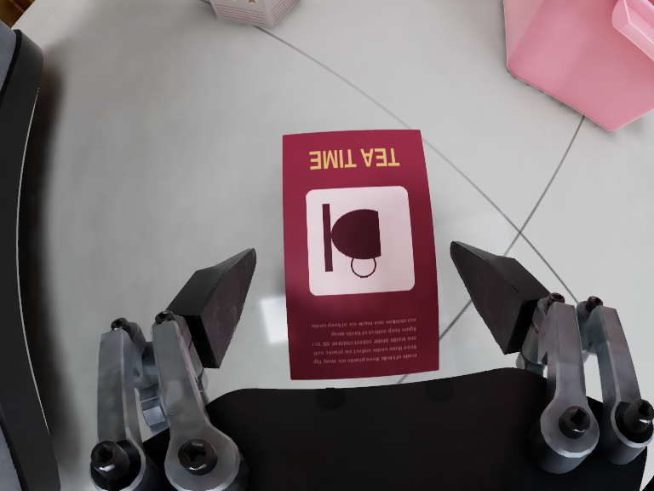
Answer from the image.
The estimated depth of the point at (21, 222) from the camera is 0.216 metres.
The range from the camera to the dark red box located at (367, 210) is 0.120 metres.
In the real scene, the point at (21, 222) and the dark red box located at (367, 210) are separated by 0.372 metres, point to point.
